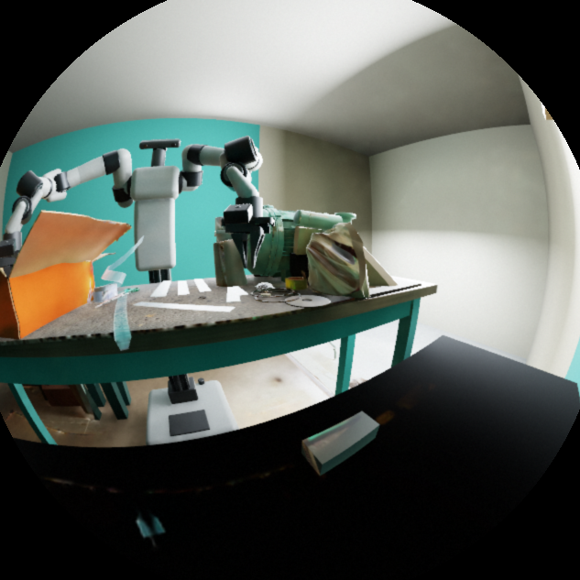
Give the depth of the camouflage bag @ (343,275) relative to the camera. Answer in millimetres. Use a full sentence.
The z-distance from the camera to the camouflage bag @ (343,275) is 452 mm.

Q: distance between the long translucent strip @ (120,335) and the spot at (230,336), in millimetres? Use a full sentence.
The distance separating the long translucent strip @ (120,335) and the spot at (230,336) is roughly 167 mm.

Is distance camera to the blue lined strip @ (196,306) smaller than 300 mm? (Y/N)
N

The big cardboard box @ (72,242) — depth, in millimetres? Use a full sentence.
The distance from the camera to the big cardboard box @ (72,242) comes out to 241 mm.

The spot at (102,233) vs the long translucent strip @ (120,335): is the first one nearer the camera? (Y/N)
N

Camera-to-cutting disc @ (297,302) range, in millimetres? Use a full sentence.
The image puts the cutting disc @ (297,302) at a depth of 388 mm.

If I'm looking through this camera, how far away is the spot at (243,506), in millimetres? Use a full sentence.
From the viewpoint of this photo, the spot at (243,506) is 173 mm away.

Looking at this photo, what's the depth of the spot at (236,202), in millimetres? Use a full sentence.
The scene depth at the spot at (236,202) is 402 mm.

